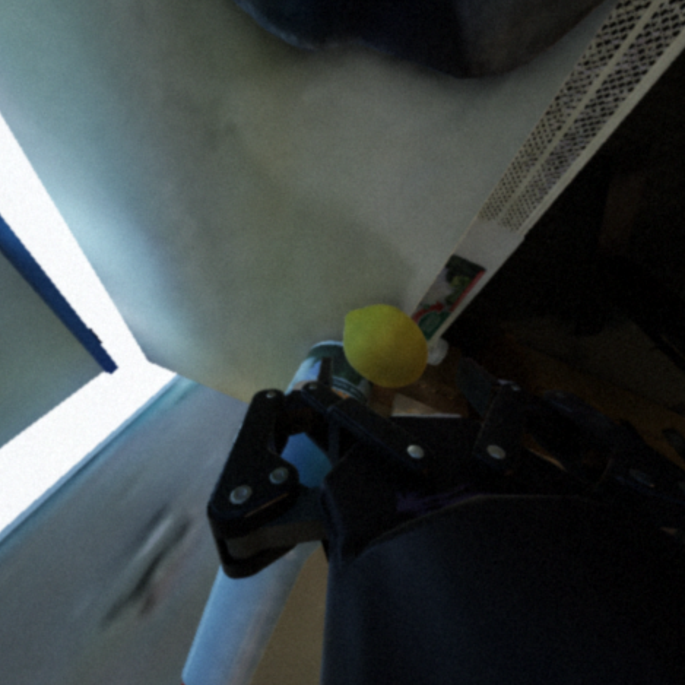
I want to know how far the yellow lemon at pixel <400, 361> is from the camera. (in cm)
about 16.8 cm
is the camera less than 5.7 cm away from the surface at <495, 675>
yep
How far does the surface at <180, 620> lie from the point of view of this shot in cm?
about 28.1 cm
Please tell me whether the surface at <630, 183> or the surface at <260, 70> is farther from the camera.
the surface at <630, 183>
